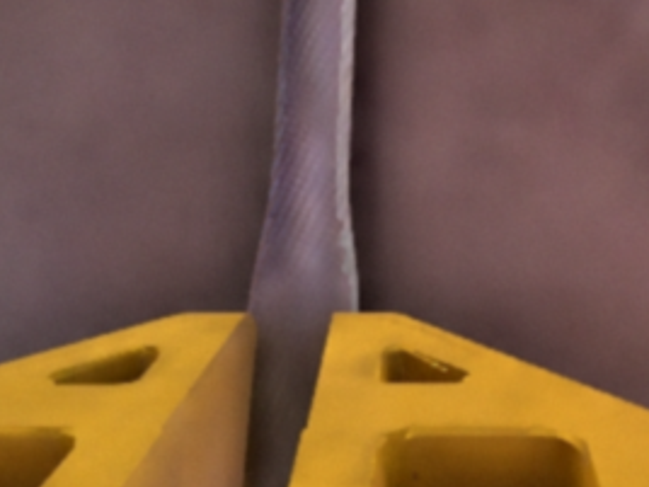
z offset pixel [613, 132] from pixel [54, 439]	33mm
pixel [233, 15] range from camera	106mm
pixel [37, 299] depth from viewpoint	101mm
